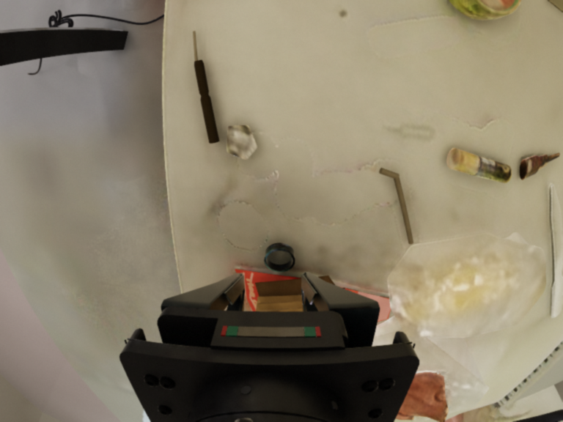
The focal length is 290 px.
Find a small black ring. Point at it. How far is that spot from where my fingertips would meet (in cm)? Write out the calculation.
Where the fingertips would meet: at (274, 284), depth ≈ 18.4 cm
Small black ring: at (282, 247), depth ≈ 19.8 cm
Ahead = object depth - fingertip depth = 19.8 - 18.4 = 1.4 cm
Right of the fingertips ≈ 0.5 cm
Down from the fingertips ≈ -2.2 cm
Straight-line distance = √(ahead² + right² + down²) = √(1.4² + 0.5² + (-2.2)²) = 2.7 cm
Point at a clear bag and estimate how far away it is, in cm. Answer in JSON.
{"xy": [453, 281], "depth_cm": 19.9}
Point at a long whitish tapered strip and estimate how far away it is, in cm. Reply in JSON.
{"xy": [556, 228], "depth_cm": 19.2}
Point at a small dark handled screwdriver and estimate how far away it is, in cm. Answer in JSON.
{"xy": [207, 110], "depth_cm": 15.2}
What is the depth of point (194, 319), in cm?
9.9
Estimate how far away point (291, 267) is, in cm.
20.6
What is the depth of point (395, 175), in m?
0.173
